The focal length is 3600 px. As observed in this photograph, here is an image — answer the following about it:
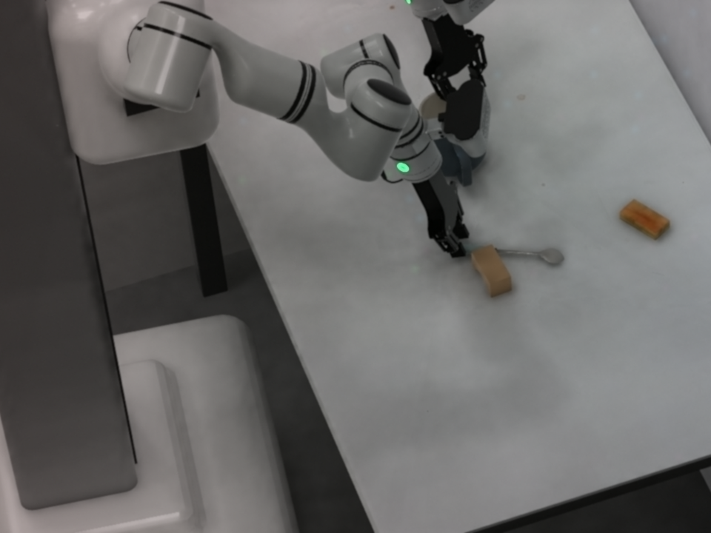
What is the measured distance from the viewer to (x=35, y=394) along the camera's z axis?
4637 millimetres

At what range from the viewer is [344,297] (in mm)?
4503

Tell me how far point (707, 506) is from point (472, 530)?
100.0 centimetres

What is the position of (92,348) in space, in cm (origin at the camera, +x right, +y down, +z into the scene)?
(-33.6, 10.4, 459.2)

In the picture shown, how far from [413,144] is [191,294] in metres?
1.22

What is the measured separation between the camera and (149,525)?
188.56 inches

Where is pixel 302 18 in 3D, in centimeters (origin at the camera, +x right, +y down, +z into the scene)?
(-7.1, -33.4, 483.3)

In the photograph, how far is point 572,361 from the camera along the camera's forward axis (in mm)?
4408

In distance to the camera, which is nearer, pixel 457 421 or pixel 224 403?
pixel 457 421

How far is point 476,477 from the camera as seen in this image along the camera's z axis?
14.114 feet

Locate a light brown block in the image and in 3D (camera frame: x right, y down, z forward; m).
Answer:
(498, 286), at (0.178, 0.025, 4.475)

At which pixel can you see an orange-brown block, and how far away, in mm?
(648, 219), 4533 mm

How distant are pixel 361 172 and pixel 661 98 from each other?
2.362 feet

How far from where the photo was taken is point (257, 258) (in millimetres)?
4576

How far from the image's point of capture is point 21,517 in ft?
15.76

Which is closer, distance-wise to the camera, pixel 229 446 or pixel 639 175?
pixel 639 175

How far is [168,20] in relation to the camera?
397.1cm

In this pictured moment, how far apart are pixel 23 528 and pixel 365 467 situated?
660mm

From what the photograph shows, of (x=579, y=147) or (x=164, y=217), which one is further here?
(x=164, y=217)
